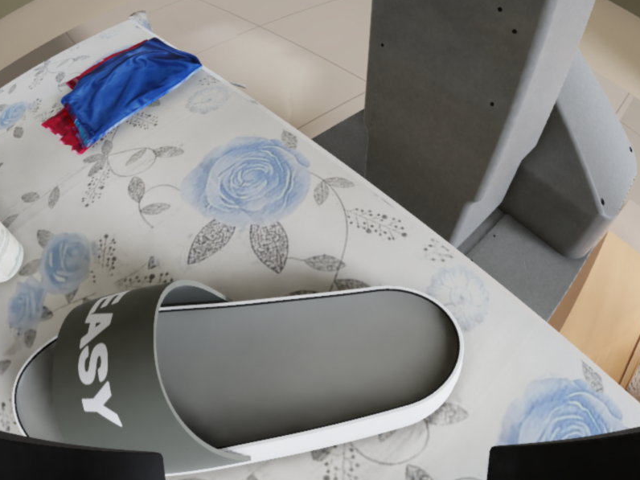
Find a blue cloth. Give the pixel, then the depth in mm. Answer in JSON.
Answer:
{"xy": [118, 75], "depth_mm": 412}

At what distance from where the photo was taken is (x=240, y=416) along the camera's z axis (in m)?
0.21

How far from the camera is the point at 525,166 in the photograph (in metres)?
0.52

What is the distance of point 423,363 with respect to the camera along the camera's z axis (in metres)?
0.22

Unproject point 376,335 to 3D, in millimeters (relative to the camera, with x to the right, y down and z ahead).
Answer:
(33, 57, 232)

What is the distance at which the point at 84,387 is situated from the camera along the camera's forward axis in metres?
0.16

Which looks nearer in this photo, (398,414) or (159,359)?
(398,414)

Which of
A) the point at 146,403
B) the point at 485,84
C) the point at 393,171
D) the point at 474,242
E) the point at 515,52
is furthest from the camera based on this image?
the point at 474,242

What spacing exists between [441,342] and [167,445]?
6.32 inches

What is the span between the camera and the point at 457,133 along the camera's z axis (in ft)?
1.25

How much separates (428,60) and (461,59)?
0.04 metres

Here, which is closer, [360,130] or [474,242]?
[474,242]

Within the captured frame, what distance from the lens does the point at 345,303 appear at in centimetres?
24.0

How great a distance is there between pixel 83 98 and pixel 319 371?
0.41 metres

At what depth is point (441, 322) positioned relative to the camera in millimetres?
232

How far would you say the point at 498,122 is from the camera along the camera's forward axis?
1.095 ft

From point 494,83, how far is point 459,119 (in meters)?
0.06

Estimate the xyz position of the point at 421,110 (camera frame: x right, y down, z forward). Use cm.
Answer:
(10.7, -13.8, 40.2)
